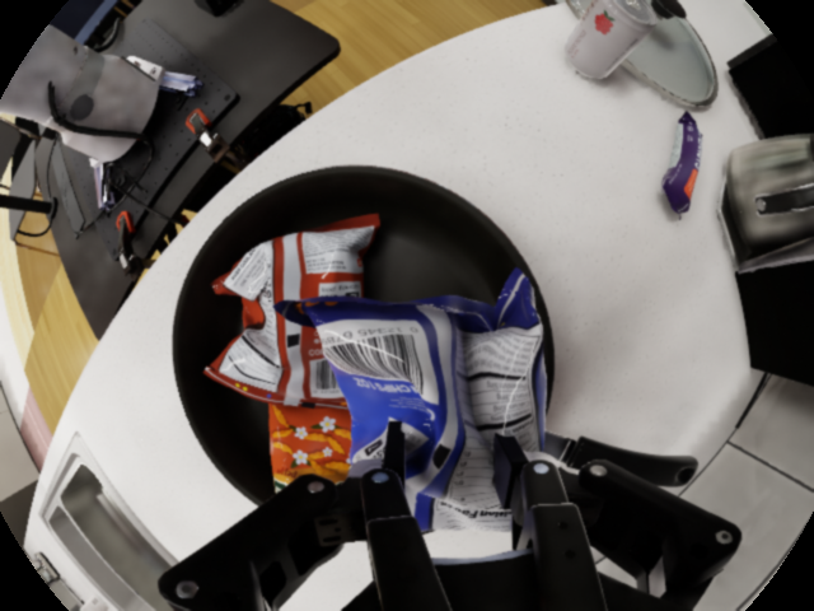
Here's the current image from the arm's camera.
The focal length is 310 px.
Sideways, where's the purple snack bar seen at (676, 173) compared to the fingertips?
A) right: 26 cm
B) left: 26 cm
A) right: 26 cm
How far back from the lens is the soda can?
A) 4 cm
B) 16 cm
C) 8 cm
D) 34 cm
B) 16 cm
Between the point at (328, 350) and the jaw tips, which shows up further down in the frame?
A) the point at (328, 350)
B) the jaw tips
B) the jaw tips
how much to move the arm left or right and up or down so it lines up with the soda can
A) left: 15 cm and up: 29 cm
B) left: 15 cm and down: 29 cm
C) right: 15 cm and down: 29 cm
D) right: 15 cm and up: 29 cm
D) right: 15 cm and up: 29 cm
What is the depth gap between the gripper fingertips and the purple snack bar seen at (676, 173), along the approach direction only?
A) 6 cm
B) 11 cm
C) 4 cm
B) 11 cm
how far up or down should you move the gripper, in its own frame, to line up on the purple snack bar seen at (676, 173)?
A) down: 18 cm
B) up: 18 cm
B) up: 18 cm
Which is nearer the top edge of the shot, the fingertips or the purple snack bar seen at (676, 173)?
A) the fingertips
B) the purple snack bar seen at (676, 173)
B) the purple snack bar seen at (676, 173)
